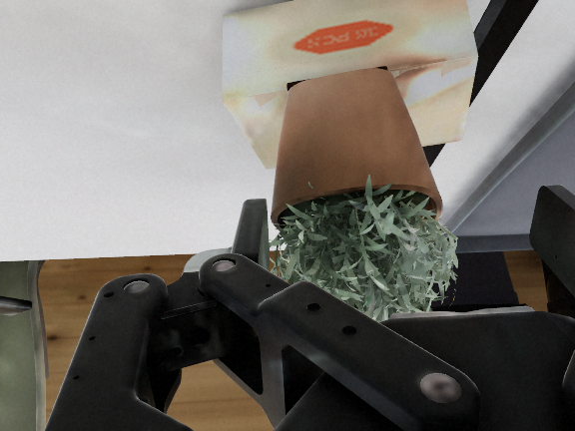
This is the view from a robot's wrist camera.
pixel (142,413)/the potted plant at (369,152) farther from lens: potted plant at (369,152)
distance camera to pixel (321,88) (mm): 245
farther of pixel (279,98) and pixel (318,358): pixel (279,98)
